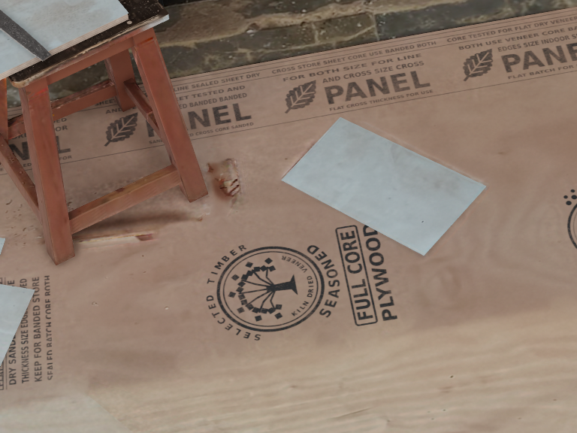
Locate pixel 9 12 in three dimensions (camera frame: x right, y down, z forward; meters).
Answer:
(-0.479, -0.350, 3.290)

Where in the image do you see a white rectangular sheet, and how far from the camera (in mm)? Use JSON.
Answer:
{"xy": [391, 194], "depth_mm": 3606}

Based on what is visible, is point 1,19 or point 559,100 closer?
point 1,19

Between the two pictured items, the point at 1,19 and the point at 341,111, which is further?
the point at 341,111

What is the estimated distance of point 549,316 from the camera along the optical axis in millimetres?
3400

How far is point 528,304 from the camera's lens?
11.224 feet

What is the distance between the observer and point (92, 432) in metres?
3.310

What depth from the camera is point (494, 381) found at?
130.63 inches

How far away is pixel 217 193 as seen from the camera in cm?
364.0

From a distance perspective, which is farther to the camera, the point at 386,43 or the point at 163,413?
the point at 386,43

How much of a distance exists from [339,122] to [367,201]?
209mm

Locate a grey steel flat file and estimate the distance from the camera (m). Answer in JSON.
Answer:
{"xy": [29, 40], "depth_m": 3.234}

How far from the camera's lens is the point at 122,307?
348.4cm

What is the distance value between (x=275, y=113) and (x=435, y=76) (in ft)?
1.074

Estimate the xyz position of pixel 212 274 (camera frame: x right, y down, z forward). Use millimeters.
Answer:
(-139, 107, 3516)

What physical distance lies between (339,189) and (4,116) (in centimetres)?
64.9

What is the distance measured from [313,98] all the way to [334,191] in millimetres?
247

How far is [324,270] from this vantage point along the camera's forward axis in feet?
11.499

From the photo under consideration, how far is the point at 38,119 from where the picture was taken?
3.308 meters
